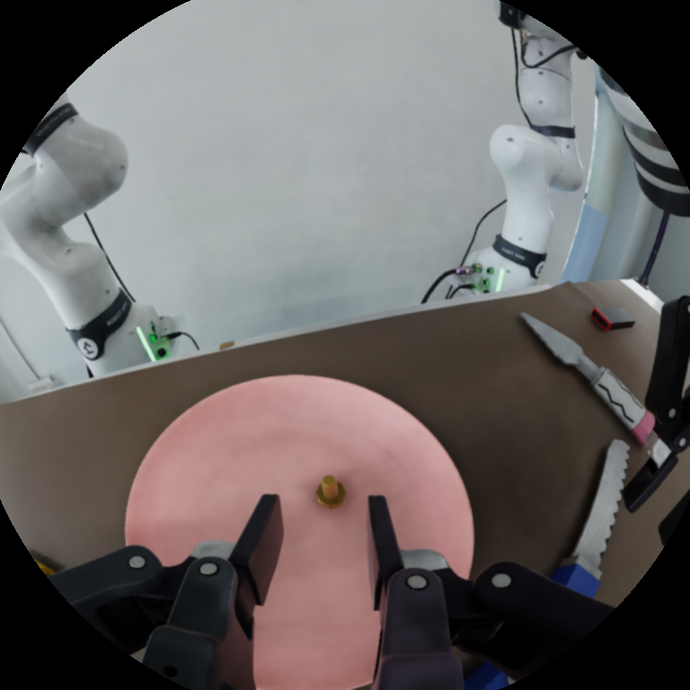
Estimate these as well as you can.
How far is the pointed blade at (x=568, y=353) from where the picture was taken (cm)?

Roughly 21.6 centimeters

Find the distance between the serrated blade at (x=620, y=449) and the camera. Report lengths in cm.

Roughly 12.4 centimeters

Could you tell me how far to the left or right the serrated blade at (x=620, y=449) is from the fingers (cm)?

Right 25.3 centimeters

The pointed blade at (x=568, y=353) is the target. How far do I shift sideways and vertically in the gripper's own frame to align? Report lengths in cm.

Right 25.7 centimeters, then up 5.3 centimeters

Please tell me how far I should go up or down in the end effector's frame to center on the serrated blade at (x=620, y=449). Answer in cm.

Down 3.0 centimeters

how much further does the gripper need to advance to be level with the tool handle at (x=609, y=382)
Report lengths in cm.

Roughly 8.5 centimeters

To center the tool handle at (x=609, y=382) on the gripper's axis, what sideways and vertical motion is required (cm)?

Right 28.1 centimeters, then up 2.4 centimeters

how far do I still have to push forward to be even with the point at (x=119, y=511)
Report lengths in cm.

Roughly 2.8 centimeters

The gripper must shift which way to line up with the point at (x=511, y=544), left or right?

Right

